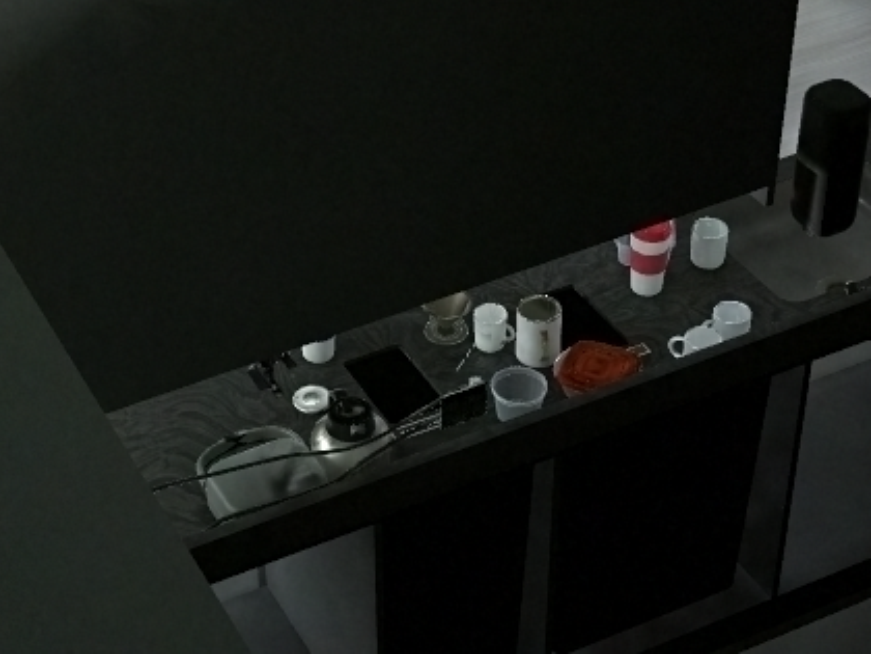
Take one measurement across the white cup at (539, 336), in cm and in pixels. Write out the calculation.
Actual size: about 15.3 cm
Edges: (539, 295), (539, 366)
Size in pixels = 366 - 295 = 71 px
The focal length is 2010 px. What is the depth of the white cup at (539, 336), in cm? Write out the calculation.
Distance from the camera = focal length * actual size / size in pixels = 2010 * 15.3 / 71 = 433.1 cm
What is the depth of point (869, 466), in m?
5.084
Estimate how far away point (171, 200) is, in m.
3.352
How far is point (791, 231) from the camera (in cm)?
486.9
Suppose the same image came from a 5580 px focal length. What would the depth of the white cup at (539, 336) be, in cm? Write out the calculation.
Distance from the camera = focal length * actual size / size in pixels = 5580 * 15.3 / 71 = 1202.5 cm
